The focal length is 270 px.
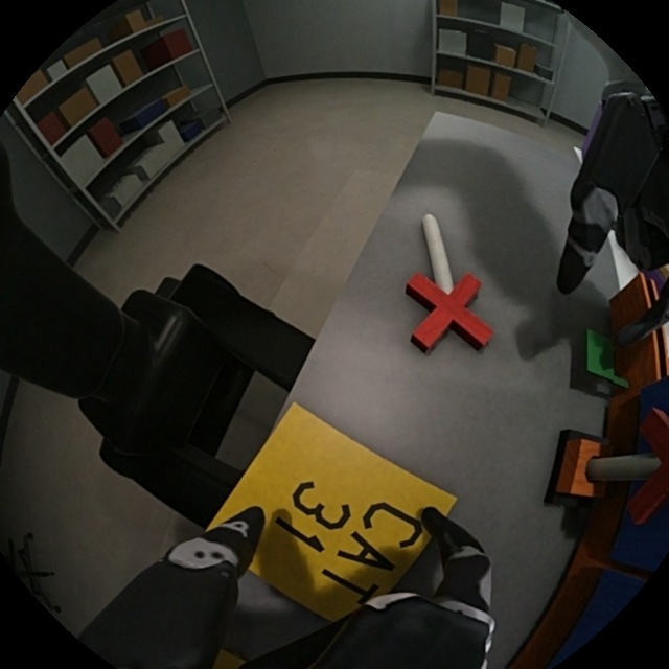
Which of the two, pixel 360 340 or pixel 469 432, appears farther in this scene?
pixel 360 340

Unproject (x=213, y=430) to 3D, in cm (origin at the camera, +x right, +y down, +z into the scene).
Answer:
(-23.4, 18.5, 47.5)

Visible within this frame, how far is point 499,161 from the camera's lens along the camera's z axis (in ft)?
0.791

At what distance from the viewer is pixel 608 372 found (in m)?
0.114

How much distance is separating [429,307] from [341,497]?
0.128 m

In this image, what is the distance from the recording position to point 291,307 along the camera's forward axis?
1085mm

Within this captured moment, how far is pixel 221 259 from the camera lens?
125.9 cm

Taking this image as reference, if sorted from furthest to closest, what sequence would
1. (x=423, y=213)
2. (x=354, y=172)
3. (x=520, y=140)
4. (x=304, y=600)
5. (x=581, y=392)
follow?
(x=354, y=172), (x=520, y=140), (x=423, y=213), (x=581, y=392), (x=304, y=600)

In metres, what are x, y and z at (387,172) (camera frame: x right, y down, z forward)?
(0.304, -0.931, 1.376)

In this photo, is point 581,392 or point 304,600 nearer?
point 304,600

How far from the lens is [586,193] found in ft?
0.215

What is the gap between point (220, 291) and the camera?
1.436ft

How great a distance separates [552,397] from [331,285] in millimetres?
1003

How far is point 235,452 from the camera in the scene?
2.889ft

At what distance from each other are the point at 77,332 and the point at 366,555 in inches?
11.67

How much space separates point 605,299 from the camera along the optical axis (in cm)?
15.8

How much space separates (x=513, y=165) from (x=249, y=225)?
133.8cm
